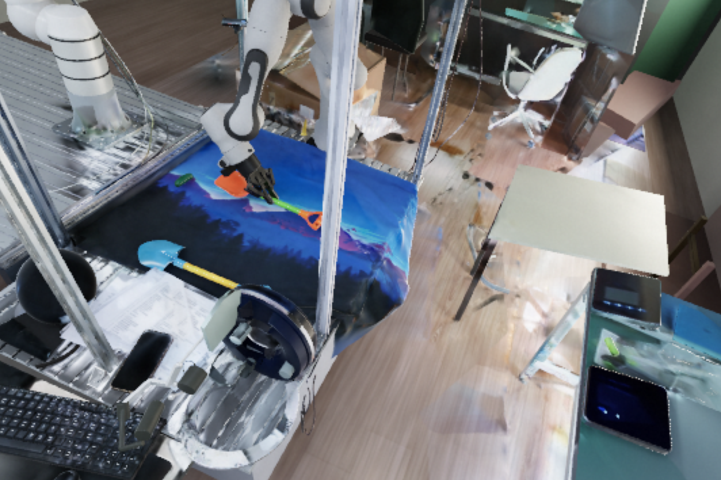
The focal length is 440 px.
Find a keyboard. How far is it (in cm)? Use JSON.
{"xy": [50, 415], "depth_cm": 93.7}
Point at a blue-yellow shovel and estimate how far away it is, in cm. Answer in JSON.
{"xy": [161, 252], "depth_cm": 127.2}
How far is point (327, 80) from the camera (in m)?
1.633
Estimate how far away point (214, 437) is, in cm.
97.1
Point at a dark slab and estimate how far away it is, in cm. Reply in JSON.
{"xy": [632, 297], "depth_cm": 149.6}
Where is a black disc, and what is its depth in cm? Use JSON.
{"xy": [34, 290], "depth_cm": 105.8}
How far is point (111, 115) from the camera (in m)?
1.494
